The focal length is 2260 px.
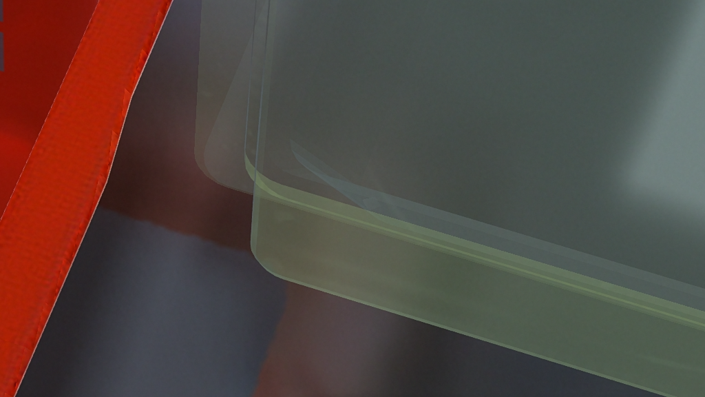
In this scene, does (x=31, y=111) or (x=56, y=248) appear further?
(x=31, y=111)

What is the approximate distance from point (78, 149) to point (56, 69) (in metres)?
0.093

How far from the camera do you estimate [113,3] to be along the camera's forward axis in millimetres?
512

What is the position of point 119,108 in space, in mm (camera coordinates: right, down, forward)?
(-52, -20, 499)

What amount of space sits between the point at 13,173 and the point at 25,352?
0.448ft

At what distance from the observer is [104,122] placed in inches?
19.57

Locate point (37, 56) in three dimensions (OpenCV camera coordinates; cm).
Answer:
(-8.2, -3.7, 58.5)

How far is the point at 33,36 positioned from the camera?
580 mm

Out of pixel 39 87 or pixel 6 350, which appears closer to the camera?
pixel 6 350

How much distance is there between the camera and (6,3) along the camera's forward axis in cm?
57.4

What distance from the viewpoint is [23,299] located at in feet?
1.564

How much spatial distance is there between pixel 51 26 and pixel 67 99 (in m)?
0.079

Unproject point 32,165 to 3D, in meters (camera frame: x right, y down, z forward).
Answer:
(-0.070, -0.007, 0.492)

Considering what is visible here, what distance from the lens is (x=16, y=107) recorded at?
23.71 inches

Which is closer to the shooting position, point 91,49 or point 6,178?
point 91,49

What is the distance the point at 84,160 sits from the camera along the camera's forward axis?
1.616 feet

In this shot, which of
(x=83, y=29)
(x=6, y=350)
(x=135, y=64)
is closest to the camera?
(x=6, y=350)

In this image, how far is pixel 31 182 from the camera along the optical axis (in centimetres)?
49.0

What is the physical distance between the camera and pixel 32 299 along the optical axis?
477mm

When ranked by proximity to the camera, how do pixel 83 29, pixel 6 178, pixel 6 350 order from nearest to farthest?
1. pixel 6 350
2. pixel 83 29
3. pixel 6 178
